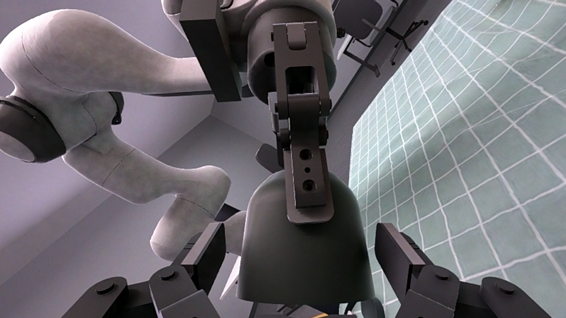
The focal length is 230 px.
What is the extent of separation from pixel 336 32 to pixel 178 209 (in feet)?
1.693

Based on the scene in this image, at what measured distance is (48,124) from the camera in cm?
39.6

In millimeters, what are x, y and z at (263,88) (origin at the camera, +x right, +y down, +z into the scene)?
(-16, -59, 196)

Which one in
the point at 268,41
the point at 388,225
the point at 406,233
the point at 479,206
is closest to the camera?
the point at 388,225

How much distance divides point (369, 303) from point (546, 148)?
28.2cm

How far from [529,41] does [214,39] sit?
0.394 metres

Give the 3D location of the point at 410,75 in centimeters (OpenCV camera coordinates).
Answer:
(33.6, -21.9, 59.0)

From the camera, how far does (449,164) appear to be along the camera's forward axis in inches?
12.59

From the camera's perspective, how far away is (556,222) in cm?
17.8

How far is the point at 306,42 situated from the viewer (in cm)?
12.0

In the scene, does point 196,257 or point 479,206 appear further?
point 479,206

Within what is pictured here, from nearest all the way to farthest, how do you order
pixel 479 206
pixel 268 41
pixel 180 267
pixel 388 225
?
1. pixel 180 267
2. pixel 388 225
3. pixel 268 41
4. pixel 479 206

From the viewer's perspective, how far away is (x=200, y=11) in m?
0.168

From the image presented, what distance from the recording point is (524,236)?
0.638ft

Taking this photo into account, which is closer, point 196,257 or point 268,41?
point 196,257

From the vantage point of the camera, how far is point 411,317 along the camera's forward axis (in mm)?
62

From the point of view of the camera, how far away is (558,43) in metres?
0.249

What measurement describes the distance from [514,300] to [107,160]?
0.618 metres

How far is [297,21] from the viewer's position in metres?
0.172

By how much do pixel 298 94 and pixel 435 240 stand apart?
283 millimetres

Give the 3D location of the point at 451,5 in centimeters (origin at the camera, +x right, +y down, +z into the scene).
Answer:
(42.3, -38.2, 55.8)

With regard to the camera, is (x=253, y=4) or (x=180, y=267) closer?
(x=180, y=267)
